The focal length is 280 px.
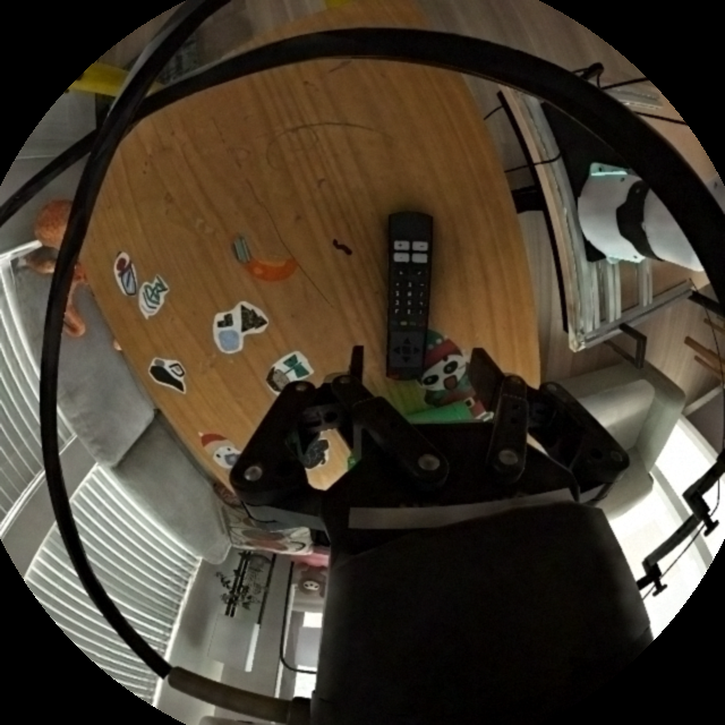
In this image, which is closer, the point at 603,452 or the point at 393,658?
the point at 393,658

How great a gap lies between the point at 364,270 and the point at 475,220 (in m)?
0.110

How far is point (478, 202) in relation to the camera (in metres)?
0.200

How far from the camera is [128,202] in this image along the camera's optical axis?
7.71 inches

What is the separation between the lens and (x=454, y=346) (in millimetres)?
267

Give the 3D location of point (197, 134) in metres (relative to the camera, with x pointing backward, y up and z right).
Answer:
(-0.169, 0.220, -0.159)

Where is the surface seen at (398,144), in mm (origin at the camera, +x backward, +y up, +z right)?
(-181, 182, 30)

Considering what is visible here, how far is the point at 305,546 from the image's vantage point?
1.144 m

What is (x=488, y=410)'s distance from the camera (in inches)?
5.14

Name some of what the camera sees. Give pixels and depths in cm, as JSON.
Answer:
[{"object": "black remote control", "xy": [410, 348], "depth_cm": 25.1}]

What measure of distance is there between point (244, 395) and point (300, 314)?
12.9 centimetres

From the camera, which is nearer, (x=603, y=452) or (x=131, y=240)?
(x=603, y=452)

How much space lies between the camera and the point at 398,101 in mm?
160

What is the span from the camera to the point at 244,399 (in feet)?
1.025

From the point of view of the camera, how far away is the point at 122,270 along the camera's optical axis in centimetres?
23.5

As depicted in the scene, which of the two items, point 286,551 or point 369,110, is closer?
point 369,110

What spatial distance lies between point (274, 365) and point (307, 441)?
0.613 ft

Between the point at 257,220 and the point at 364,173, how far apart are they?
10.2 cm
